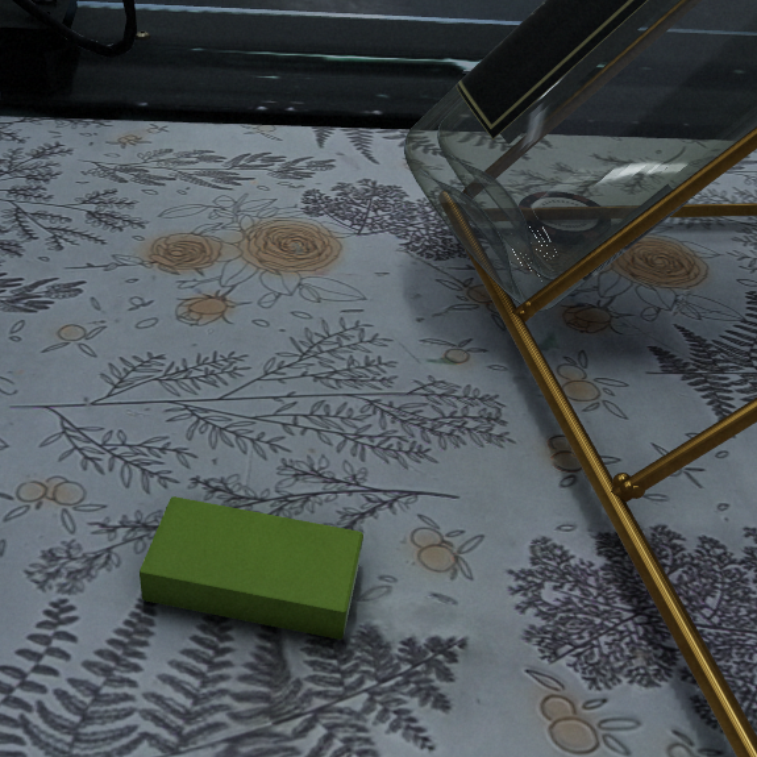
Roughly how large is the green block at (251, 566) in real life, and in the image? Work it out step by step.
Actual size ≈ 5.3 cm
Edge pixels: (150, 546), (353, 586)
Apparent size = √((353 - 150)² + (586 - 546)²) = 207 px
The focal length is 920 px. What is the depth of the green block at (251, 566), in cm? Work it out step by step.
Depth = focal length · actual size / apparent size = 920 · 5.3 / 207 = 23.6 cm
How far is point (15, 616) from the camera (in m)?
0.233
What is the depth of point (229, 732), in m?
0.214
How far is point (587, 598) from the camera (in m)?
0.248
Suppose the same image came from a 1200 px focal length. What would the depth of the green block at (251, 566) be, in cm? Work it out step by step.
Depth = focal length · actual size / apparent size = 1200 · 5.3 / 207 = 30.7 cm
